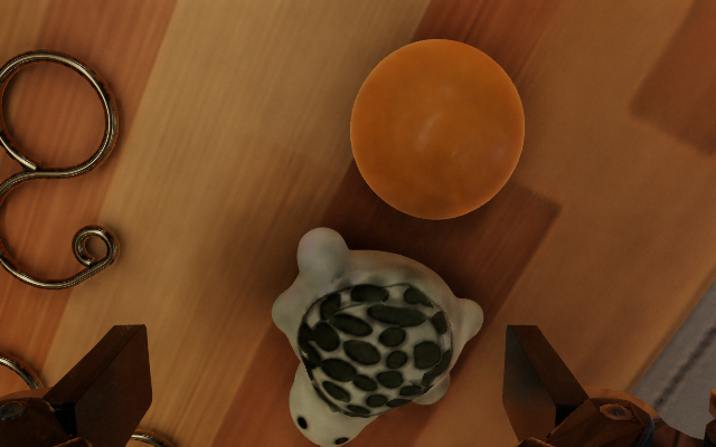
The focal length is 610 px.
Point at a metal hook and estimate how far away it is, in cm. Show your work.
Location: (15, 151)
Edges: (59, 50), (59, 178)
Span in pixels = 178 − 50 = 128 px
True span ≈ 3.5 cm
Distance = focal length × true span / span in pixels = 610 × 3.5 / 128 = 16.7 cm
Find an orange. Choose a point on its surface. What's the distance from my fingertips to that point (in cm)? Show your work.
Where the fingertips would meet: at (329, 337), depth ≈ 16.0 cm
Orange: at (413, 146), depth ≈ 12.9 cm
Forward = object depth − fingertip depth = 12.9 − 16.0 = -3.1 cm
Right of the fingertips ≈ 1.9 cm
Down from the fingertips ≈ -4.6 cm
Distance = √(forward² + right² + down²) = √((-3.1)² + 1.9² + (-4.6)²) = 5.9 cm
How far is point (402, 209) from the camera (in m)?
0.14
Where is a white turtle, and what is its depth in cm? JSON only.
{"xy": [347, 310], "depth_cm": 15.5}
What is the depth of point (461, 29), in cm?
16.0
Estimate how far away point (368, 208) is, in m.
0.18
